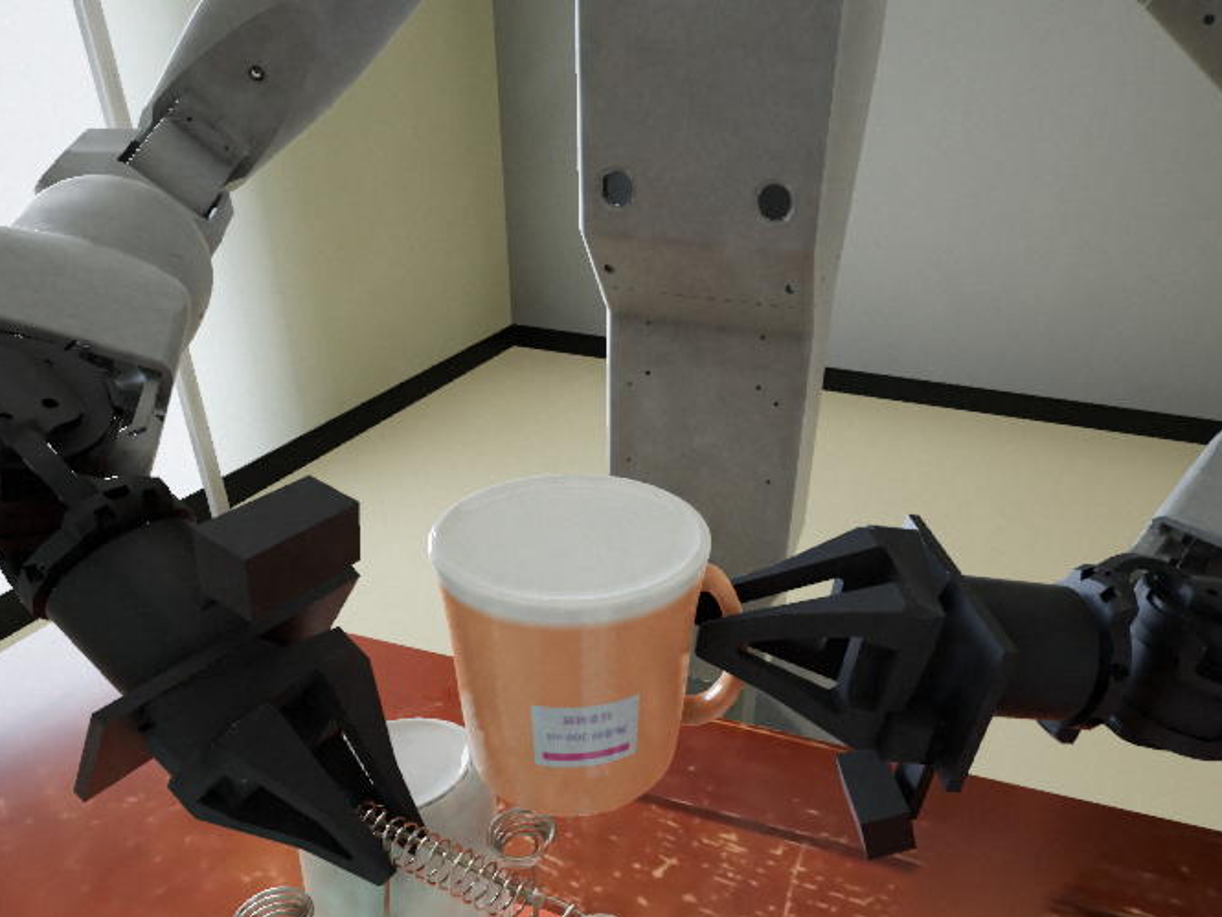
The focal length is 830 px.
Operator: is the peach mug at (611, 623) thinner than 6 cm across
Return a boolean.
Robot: False
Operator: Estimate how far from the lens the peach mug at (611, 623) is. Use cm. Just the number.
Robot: 26.2
